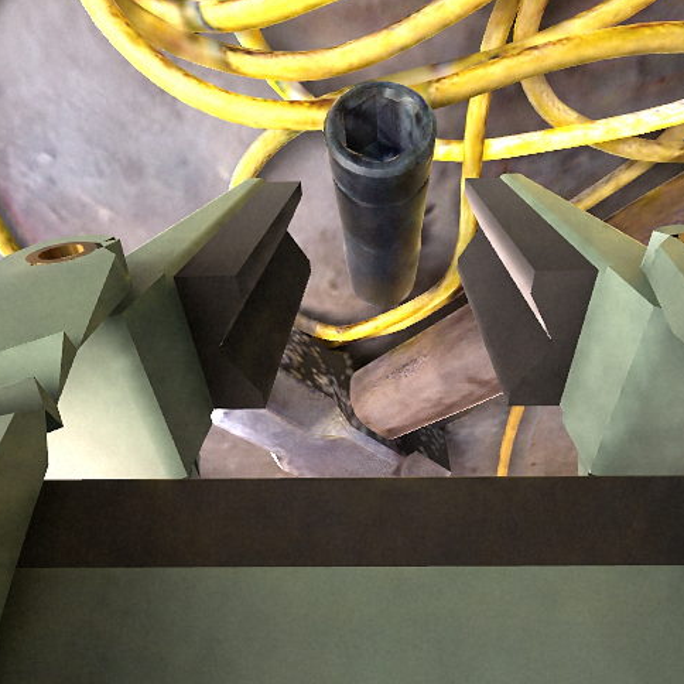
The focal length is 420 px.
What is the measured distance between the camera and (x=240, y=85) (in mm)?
123

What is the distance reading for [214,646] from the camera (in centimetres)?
1.7

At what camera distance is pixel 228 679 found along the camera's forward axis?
1.6cm

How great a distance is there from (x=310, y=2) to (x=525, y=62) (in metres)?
0.049

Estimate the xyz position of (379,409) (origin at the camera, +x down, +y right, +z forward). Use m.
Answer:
(0.025, 0.015, 0.156)

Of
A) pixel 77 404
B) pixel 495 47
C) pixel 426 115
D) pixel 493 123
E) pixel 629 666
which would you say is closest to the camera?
pixel 629 666

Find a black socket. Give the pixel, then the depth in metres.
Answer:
(402,136), 0.091 metres

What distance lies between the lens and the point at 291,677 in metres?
0.016

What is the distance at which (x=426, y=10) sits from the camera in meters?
0.094

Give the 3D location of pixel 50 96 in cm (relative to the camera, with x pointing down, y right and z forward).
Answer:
(-6.9, -8.1, 12.7)

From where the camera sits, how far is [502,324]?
0.221 feet

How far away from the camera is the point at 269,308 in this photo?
0.245 feet

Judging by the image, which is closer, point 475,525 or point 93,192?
point 475,525

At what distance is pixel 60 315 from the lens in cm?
3.5

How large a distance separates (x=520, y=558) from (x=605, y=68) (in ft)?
0.490

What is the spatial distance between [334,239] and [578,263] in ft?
0.369

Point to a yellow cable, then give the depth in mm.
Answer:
(519, 411), 206 mm

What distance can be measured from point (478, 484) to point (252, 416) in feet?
0.433

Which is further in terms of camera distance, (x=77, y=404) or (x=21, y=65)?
(x=21, y=65)
